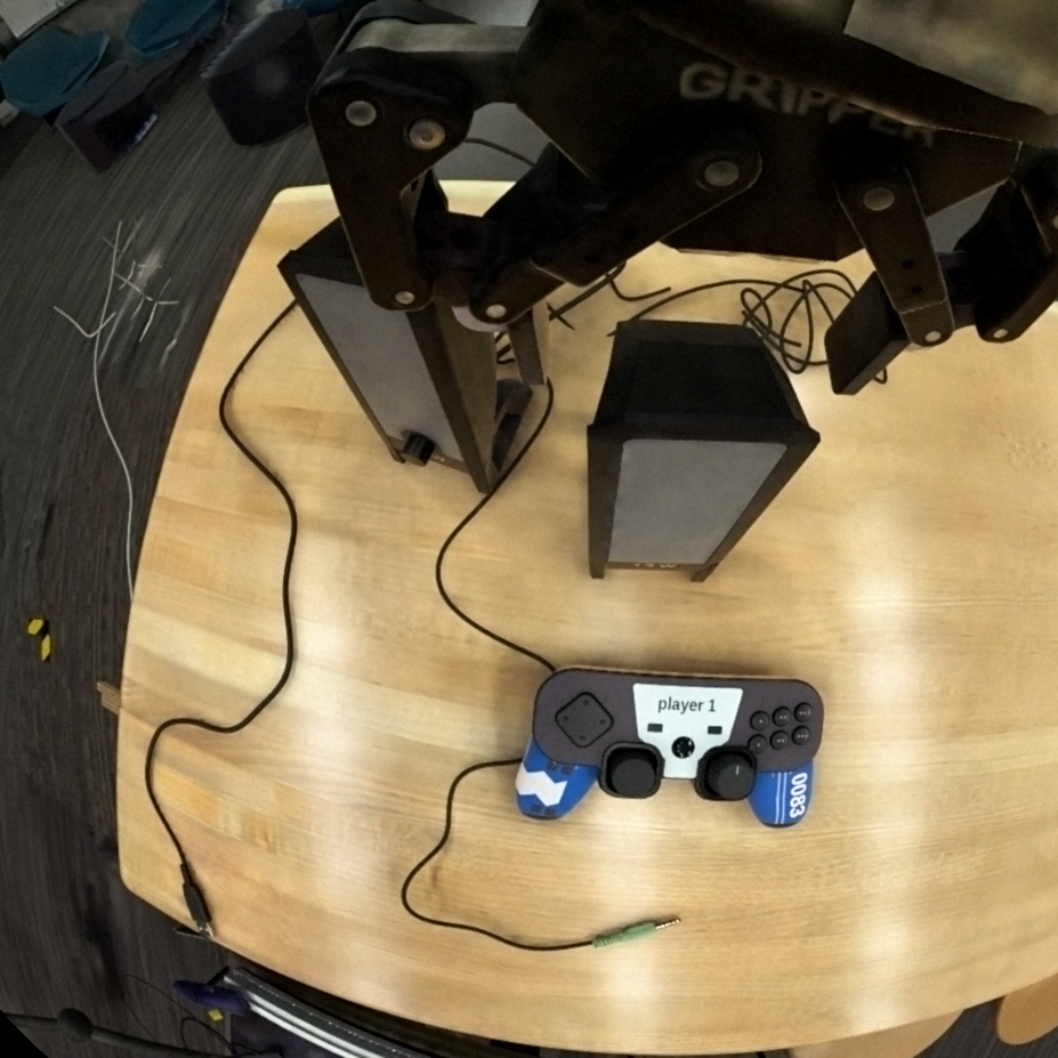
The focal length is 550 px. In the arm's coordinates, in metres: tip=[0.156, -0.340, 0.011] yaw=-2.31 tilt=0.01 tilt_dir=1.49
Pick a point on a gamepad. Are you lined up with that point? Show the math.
Gamepad: at (713, 717)
Where the gripper would land: (656, 465)
Offset right in the picture: about 0.028 m
Offset up in the picture: about -0.118 m
Picture right, in the arm's axes = (cos(yaw), sin(yaw)) = (cos(-2.31), sin(-2.31)) = (-0.674, -0.739)
Picture up, in the arm's axes = (-sin(yaw), cos(yaw)) = (0.739, -0.674)
Move = offset right * picture right + offset up * picture up = 0.028 * (-0.674, -0.739) + (-0.118) * (0.739, -0.674) = (-0.106, 0.059) m
Goal = tip + move = (0.156, -0.340) + (-0.106, 0.059) = (0.050, -0.281) m
Length of the move = sqrt((-0.106)^2 + 0.059^2) = 0.121 m
Lined up (within 0.02 m)? 0.121 >= 0.02, so no
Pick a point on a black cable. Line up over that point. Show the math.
Black cable: at (447, 826)
Where the gripper would land: (656, 465)
Offset right in the picture: about -0.106 m
Offset up in the picture: about -0.191 m
Picture right, in the arm's axes = (cos(yaw), sin(yaw)) = (cos(-2.31), sin(-2.31)) = (-0.674, -0.739)
Picture up, in the arm's axes = (-sin(yaw), cos(yaw)) = (0.739, -0.674)
Move = offset right * picture right + offset up * picture up = -0.106 * (-0.674, -0.739) + (-0.191) * (0.739, -0.674) = (-0.070, 0.207) m
Goal = tip + move = (0.156, -0.340) + (-0.070, 0.207) = (0.086, -0.133) m
Length of the move = sqrt((-0.070)^2 + 0.207^2) = 0.219 m
Lined up before the move (within 0.02 m)? 0.219 >= 0.02, so no
